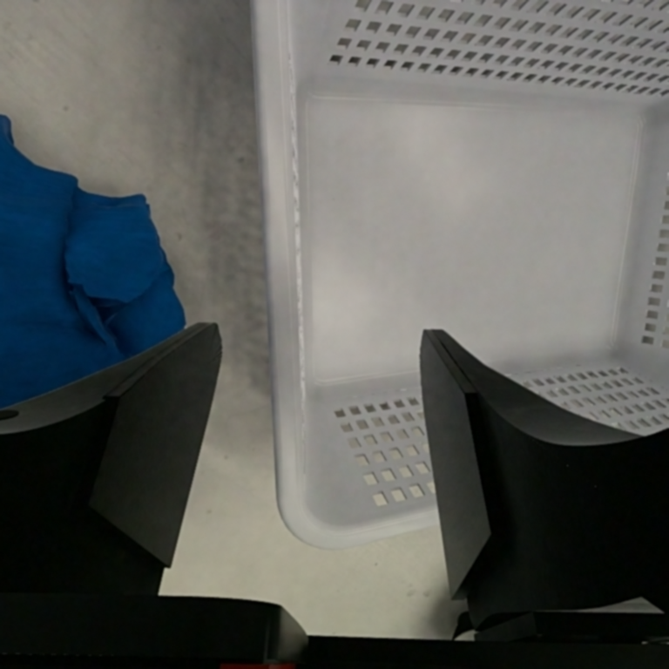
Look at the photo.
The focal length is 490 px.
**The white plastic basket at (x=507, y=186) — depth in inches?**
13.3 in

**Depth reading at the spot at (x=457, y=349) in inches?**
4.9 in

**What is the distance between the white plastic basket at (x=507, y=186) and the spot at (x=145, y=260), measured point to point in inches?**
9.9 in

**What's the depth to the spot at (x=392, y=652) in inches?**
2.7 in

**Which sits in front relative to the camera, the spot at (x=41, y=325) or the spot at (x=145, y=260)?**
the spot at (x=41, y=325)

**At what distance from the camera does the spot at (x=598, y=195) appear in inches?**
14.4 in

